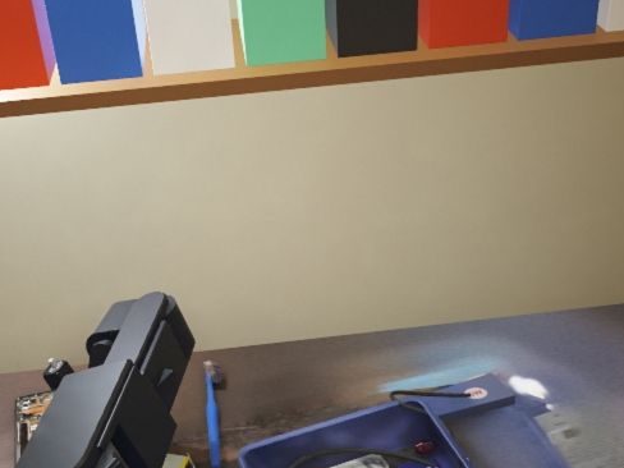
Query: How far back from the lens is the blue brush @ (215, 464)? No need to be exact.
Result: 117 cm
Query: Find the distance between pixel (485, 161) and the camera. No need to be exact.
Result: 129 cm
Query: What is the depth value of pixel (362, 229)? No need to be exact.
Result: 132 cm
